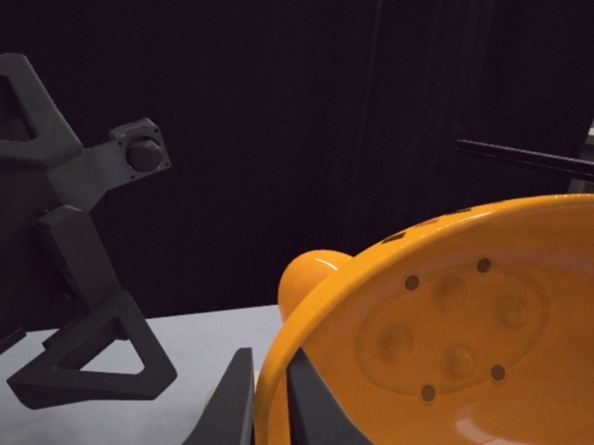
Q1. depth from camera for point 420,54
Answer in mm.
A1. 1610 mm

Q2. Estimate the camera's range to point 66,257. Answer in mm.
A2. 232 mm

Q3. Compare the depth of point 58,431 and point 8,194. Which is farther?
A3. point 58,431

Q4. Point 153,280 — depth in mm?
A4. 1370 mm

Q5. how far apart point 58,431 and point 153,280
Answer in mm.
A5. 1068 mm

Q6. Could you estimate how far point 371,431 is from the camera in mm?
A6. 135 mm

Q7. Range to point 325,148 in mm?
A7. 1547 mm

